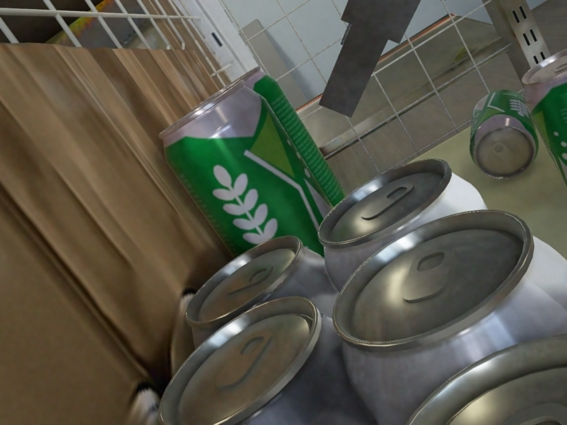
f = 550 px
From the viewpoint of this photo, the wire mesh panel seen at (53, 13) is 279 millimetres away.
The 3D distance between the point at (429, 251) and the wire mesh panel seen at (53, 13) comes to 230 millimetres.
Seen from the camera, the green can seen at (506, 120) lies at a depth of 519 millimetres.
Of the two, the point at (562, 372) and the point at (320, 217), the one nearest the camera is the point at (562, 372).
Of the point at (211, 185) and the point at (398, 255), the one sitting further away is the point at (211, 185).
